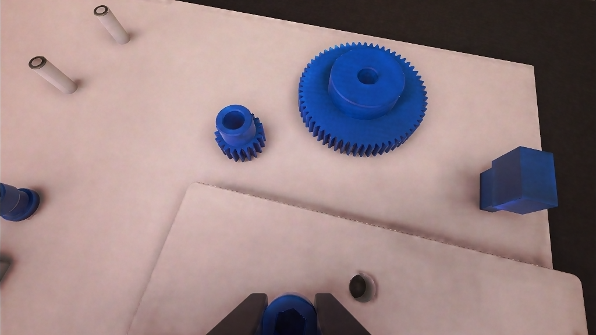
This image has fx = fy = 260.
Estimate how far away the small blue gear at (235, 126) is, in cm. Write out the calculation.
True size ≈ 2.5 cm
Endpoints: (225, 107), (251, 155)
Apparent size = √((251 − 225)² + (155 − 107)²) = 55 px
Depth = focal length × true size ÷ apparent size = 260 × 2.5 ÷ 55 = 11.8 cm
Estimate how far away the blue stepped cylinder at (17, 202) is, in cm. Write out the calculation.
True size ≈ 1.4 cm
Endpoints: (13, 221), (20, 188)
Apparent size = √((20 − 13)² + (221 − 188)²) = 34 px
Depth = focal length × true size ÷ apparent size = 260 × 1.4 ÷ 34 = 10.7 cm
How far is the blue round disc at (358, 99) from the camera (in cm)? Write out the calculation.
True size ≈ 6.2 cm
Endpoints: (298, 99), (427, 99)
Apparent size = 427 − 298 = 129 px
Depth = focal length × true size ÷ apparent size = 260 × 6.2 ÷ 129 = 12.5 cm
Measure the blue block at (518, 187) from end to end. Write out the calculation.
True size ≈ 2.7 cm
Endpoints: (518, 146), (518, 213)
Apparent size = 213 − 146 = 67 px
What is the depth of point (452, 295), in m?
0.09
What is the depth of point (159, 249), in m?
0.11
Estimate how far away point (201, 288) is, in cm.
9.2
